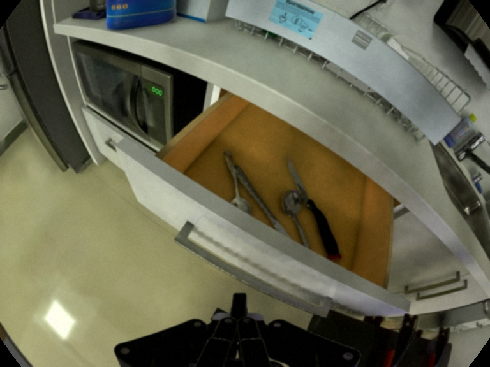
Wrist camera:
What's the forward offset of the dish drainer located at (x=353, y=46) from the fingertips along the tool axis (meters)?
0.11 m.
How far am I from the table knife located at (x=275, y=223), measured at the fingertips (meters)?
0.19 m.
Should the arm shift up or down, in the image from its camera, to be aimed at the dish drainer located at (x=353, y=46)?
Up.
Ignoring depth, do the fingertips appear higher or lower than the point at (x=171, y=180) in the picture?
Lower.
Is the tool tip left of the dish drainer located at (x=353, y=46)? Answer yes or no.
Yes.
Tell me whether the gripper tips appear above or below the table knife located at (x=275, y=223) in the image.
Below.
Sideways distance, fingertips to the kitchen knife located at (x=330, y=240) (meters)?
Right 0.16 m.
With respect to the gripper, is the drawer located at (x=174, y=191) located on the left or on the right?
Left.
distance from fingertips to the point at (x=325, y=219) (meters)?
0.26 m.
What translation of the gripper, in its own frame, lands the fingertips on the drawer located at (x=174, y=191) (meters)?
Left 0.07 m, up 0.09 m, forward 0.04 m.
